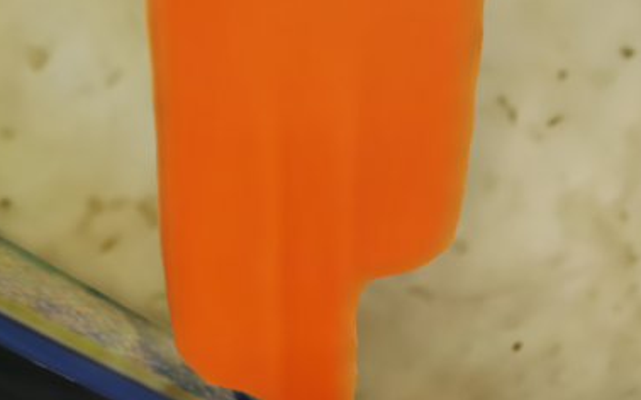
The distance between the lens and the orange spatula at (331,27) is 7.6 cm.
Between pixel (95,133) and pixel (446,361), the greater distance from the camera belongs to pixel (446,361).
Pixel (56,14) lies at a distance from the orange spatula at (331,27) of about 11.2 cm.
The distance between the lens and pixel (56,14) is 14.6 cm.
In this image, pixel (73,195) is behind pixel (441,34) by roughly 7.9 cm.
